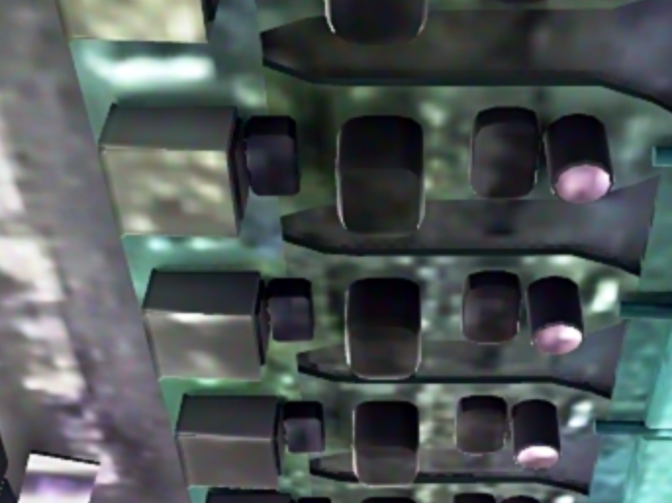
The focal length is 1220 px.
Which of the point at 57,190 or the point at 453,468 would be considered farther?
the point at 453,468

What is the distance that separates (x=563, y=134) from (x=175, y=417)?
0.262 feet

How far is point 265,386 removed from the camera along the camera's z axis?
0.176m

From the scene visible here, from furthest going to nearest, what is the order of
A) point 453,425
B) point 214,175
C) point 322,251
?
point 453,425
point 322,251
point 214,175

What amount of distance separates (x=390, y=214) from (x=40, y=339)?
6.2 cm

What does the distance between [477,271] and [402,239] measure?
0.010 meters

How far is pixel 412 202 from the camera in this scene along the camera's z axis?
0.133 m

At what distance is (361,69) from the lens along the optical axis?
0.131 meters

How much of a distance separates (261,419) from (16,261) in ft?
0.134

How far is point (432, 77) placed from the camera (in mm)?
132

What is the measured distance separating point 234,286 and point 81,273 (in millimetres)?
21

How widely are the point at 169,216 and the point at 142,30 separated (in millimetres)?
27

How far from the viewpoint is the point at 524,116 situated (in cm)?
13.2

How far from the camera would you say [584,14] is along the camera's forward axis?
0.409 ft

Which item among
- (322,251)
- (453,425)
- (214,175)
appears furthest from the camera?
(453,425)

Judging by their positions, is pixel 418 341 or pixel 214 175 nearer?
pixel 214 175

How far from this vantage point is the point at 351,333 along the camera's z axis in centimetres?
15.3

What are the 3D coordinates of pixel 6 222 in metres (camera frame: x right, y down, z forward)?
(-0.041, -0.004, 0.153)

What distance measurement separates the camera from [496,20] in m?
0.126

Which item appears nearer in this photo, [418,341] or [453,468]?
[418,341]

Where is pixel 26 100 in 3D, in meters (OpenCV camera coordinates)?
(-0.034, -0.017, 0.137)

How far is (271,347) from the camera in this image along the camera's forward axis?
0.168 m

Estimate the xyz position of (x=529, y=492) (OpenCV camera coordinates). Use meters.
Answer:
(0.032, 0.039, 0.197)
